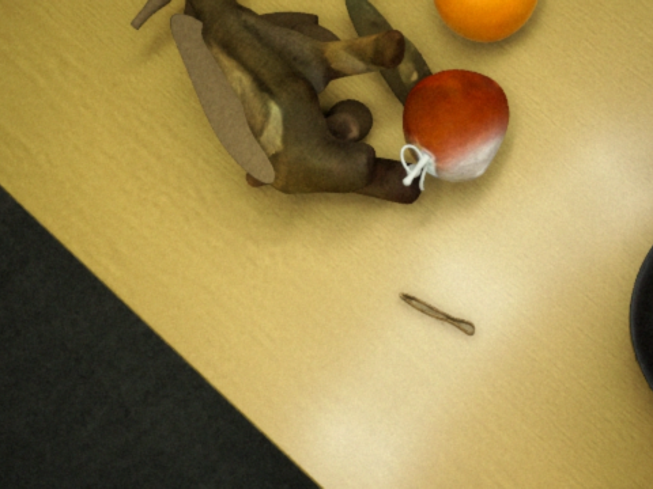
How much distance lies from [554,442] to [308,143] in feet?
0.830

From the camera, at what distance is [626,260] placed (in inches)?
34.71

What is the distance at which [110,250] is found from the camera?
0.924 metres

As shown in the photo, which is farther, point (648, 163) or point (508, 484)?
point (648, 163)

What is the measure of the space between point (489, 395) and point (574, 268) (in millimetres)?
106

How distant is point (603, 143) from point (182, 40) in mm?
301

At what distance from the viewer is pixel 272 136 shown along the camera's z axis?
2.818 ft

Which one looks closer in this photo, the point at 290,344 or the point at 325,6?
the point at 290,344

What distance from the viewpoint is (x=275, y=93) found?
855mm

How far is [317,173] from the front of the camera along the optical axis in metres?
0.861

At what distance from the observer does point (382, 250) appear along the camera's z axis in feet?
2.961

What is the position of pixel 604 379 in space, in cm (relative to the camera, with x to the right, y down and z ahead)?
(18.3, 8.9, 85.7)

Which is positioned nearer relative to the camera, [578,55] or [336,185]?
[336,185]

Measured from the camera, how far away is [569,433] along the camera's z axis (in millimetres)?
847

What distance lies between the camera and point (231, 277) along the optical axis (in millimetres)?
908

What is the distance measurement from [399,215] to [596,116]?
0.157 m

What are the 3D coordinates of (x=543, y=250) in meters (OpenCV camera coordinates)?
(0.148, 0.004, 0.890)
